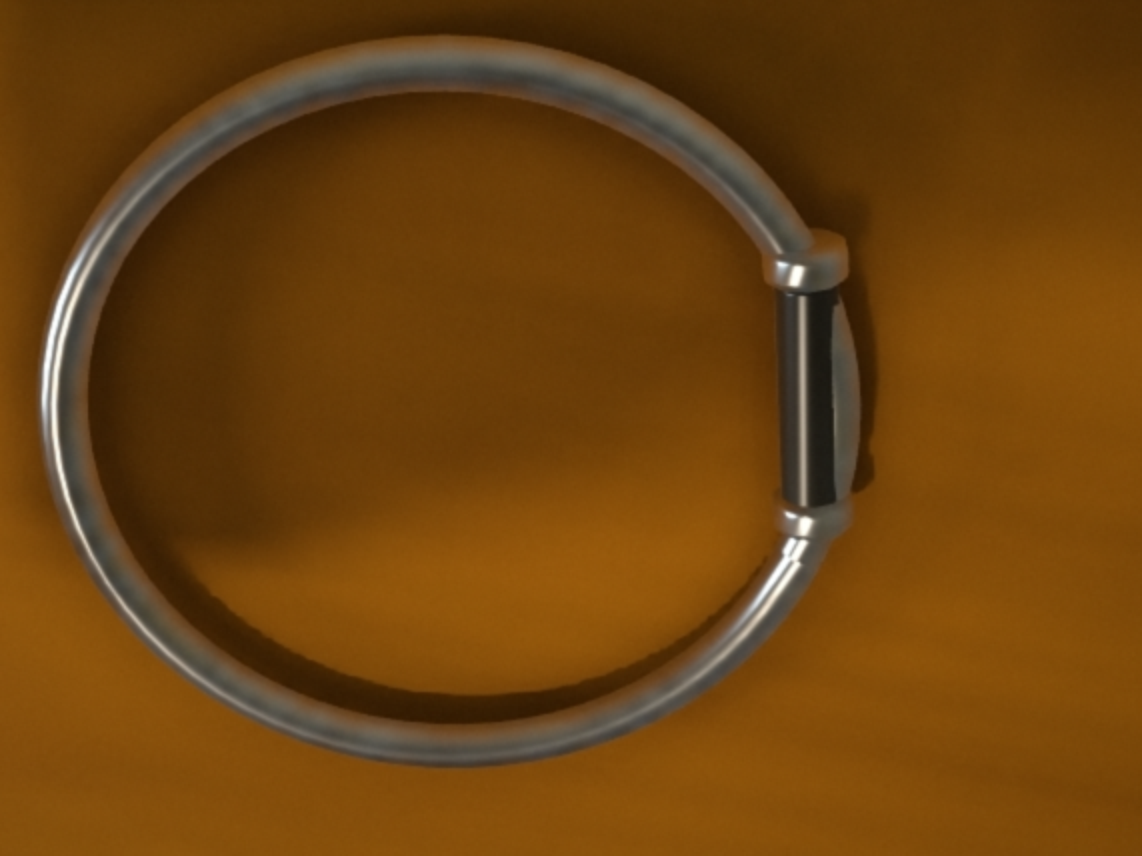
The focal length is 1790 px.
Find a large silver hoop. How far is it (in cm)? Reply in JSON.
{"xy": [809, 307], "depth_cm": 10.6}
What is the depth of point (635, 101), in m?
0.101
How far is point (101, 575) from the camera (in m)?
0.116
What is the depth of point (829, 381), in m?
0.108
